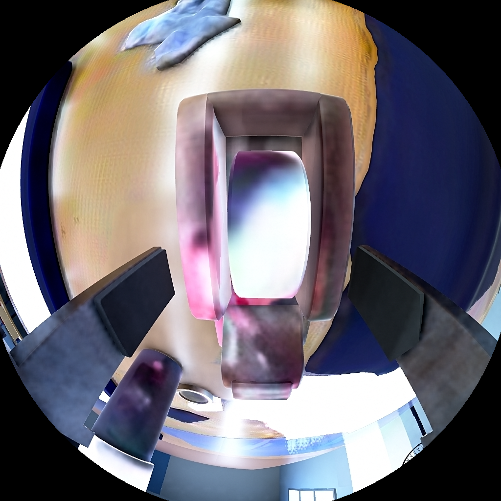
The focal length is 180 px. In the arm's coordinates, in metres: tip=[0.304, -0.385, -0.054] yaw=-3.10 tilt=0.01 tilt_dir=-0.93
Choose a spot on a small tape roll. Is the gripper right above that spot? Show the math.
Small tape roll: at (202, 399)
Going straight down, the gripper lands at: (260, 269)
Offset right in the picture ≈ -0.077 m
Offset up in the picture ≈ -0.217 m
Picture right, in the arm's axes = (cos(yaw), sin(yaw)) = (cos(-3.10), sin(-3.10)) = (-0.999, -0.042)
Picture up, in the arm's axes = (-sin(yaw), cos(yaw)) = (0.042, -0.999)
Move = offset right · picture right + offset up · picture up = -0.077 · (-0.999, -0.042) + (-0.217) · (0.042, -0.999) = (0.068, 0.220) m
New position = tip + move = (0.304, -0.385) + (0.068, 0.220) = (0.372, -0.165) m
Distance to move = √(0.068² + 0.220²) = 0.230 m
Lined up (within 0.02 m)? 0.230 ≥ 0.02, so no
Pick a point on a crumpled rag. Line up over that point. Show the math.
Crumpled rag: at (175, 60)
Going straight down, the gripper lands at: (260, 269)
Offset right in the picture ≈ -0.054 m
Offset up in the picture ≈ 0.137 m
Picture right, in the arm's axes = (cos(yaw), sin(yaw)) = (cos(-3.10), sin(-3.10)) = (-0.999, -0.042)
Picture up, in the arm's axes = (-sin(yaw), cos(yaw)) = (0.042, -0.999)
Move = offset right · picture right + offset up · picture up = -0.054 · (-0.999, -0.042) + 0.137 · (0.042, -0.999) = (0.060, -0.135) m
New position = tip + move = (0.304, -0.385) + (0.060, -0.135) = (0.364, -0.520) m
Distance to move = √(0.060² + (-0.135)²) = 0.148 m
Already lined up (within 0.02 m)? 0.148 ≥ 0.02, so no
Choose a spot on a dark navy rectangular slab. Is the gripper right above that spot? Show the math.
Dark navy rectangular slab: at (58, 296)
Going straight down, the gripper lands at: (260, 269)
Offset right in the picture ≈ -0.246 m
Offset up in the picture ≈ -0.057 m
Picture right, in the arm's axes = (cos(yaw), sin(yaw)) = (cos(-3.10), sin(-3.10)) = (-0.999, -0.042)
Picture up, in the arm's axes = (-sin(yaw), cos(yaw)) = (0.042, -0.999)
Move = offset right · picture right + offset up · picture up = -0.246 · (-0.999, -0.042) + (-0.057) · (0.042, -0.999) = (0.243, 0.067) m
New position = tip + move = (0.304, -0.385) + (0.243, 0.067) = (0.547, -0.318) m
Distance to move = √(0.243² + 0.067²) = 0.252 m
Lined up (within 0.02 m)? 0.252 ≥ 0.02, so no
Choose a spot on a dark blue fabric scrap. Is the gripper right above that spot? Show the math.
Dark blue fabric scrap: at (187, 414)
Going straight down, the gripper lands at: (260, 269)
Offset right in the picture ≈ -0.134 m
Offset up in the picture ≈ -0.328 m
Picture right, in the arm's axes = (cos(yaw), sin(yaw)) = (cos(-3.10), sin(-3.10)) = (-0.999, -0.042)
Picture up, in the arm's axes = (-sin(yaw), cos(yaw)) = (0.042, -0.999)
Move = offset right · picture right + offset up · picture up = -0.134 · (-0.999, -0.042) + (-0.328) · (0.042, -0.999) = (0.120, 0.333) m
New position = tip + move = (0.304, -0.385) + (0.120, 0.333) = (0.424, -0.052) m
Distance to move = √(0.120² + 0.333²) = 0.354 m
Lined up (within 0.02 m)? 0.354 ≥ 0.02, so no
